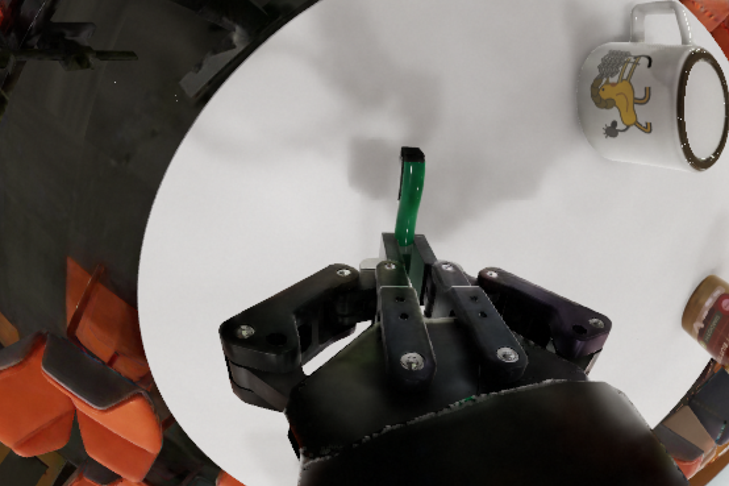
**Question:** Right or left: which way to slide the gripper toward the brown jar at (699,318)? Use a full sentence.
**Answer:** Compared with the jaws, the brown jar at (699,318) is off to the right.

**Question:** How far away from the viewer does the brown jar at (699,318) sit in millimetres? Use a full sentence.
**Answer:** Looking through the camera, the brown jar at (699,318) is about 217 mm away.

**Question:** How much higher or lower than the tool line is the brown jar at (699,318), as seen by the wrist camera in millimetres? Use a full sentence.
**Answer:** The TCP, moving up or down in the tool frame to center on the brown jar at (699,318), needs to go 127 mm down.

